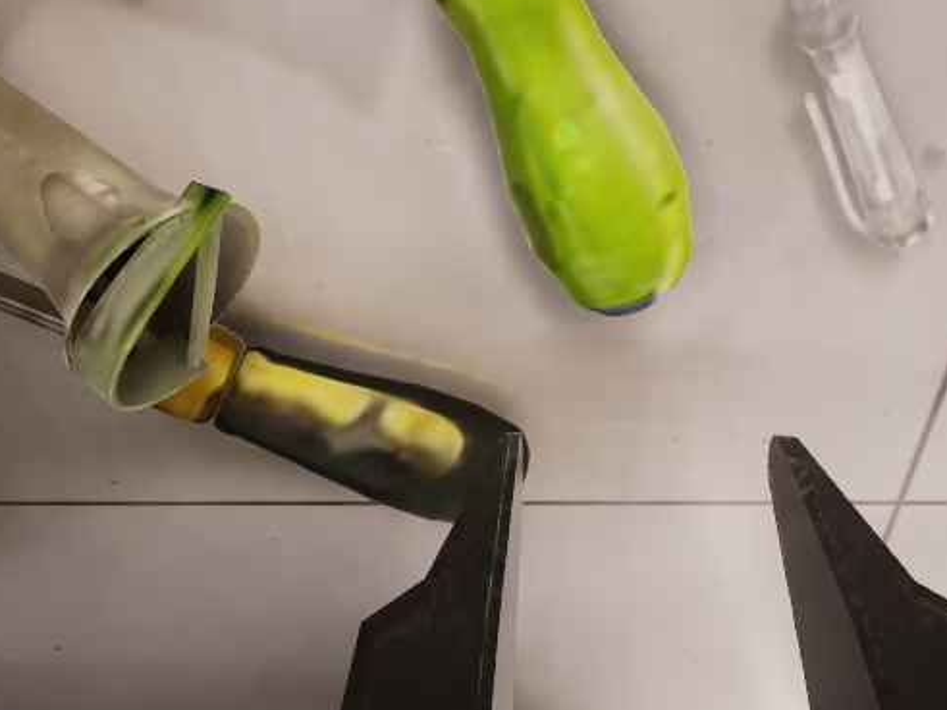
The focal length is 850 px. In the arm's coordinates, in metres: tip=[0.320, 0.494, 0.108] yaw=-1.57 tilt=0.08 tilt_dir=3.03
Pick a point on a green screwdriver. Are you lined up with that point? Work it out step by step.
Green screwdriver: at (564, 97)
Where the gripper would land: (622, 113)
Error right in the picture ≈ -0.012 m
Error up in the picture ≈ 0.004 m
Picture right, in the arm's axes = (cos(yaw), sin(yaw)) = (cos(-1.57), sin(-1.57)) = (0.001, -1.000)
Picture up, in the arm's axes = (-sin(yaw), cos(yaw)) = (1.000, 0.001)
Move = error right * picture right + error up * picture up = -0.012 * (0.001, -1.000) + 0.004 * (1.000, 0.001) = (0.004, 0.012) m
Goal = tip + move = (0.320, 0.494) + (0.004, 0.012) = (0.324, 0.506) m
Length of the move = sqrt(0.004^2 + 0.012^2) = 0.013 m
Lined up (within 0.02 m)? 0.013 < 0.02, so yes
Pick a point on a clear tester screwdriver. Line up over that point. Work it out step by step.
Clear tester screwdriver: at (872, 151)
Where the gripper would land: (622, 113)
Error right in the picture ≈ 0.058 m
Error up in the picture ≈ -0.013 m
Picture right, in the arm's axes = (cos(yaw), sin(yaw)) = (cos(-1.57), sin(-1.57)) = (0.001, -1.000)
Picture up, in the arm's axes = (-sin(yaw), cos(yaw)) = (1.000, 0.001)
Move = error right * picture right + error up * picture up = 0.058 * (0.001, -1.000) + (-0.013) * (1.000, 0.001) = (-0.013, -0.058) m
Goal = tip + move = (0.320, 0.494) + (-0.013, -0.058) = (0.307, 0.436) m
Length of the move = sqrt((-0.013)^2 + (-0.058)^2) = 0.059 m
Lined up before moving (within 0.02 m)? 0.059 >= 0.02, so no
